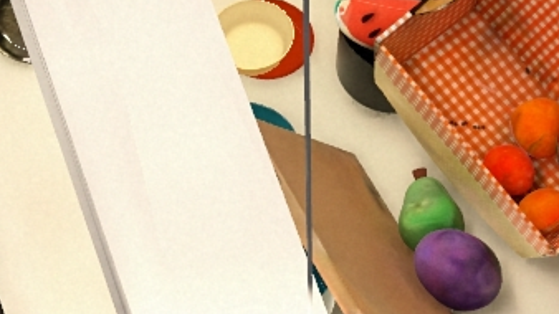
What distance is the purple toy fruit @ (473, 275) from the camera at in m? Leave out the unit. 4.49
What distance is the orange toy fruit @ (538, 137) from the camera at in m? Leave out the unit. 4.57
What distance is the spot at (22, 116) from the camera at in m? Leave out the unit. 4.69
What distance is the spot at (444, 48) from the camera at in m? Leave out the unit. 4.62
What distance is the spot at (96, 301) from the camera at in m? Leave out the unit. 4.56
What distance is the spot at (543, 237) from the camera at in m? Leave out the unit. 4.49
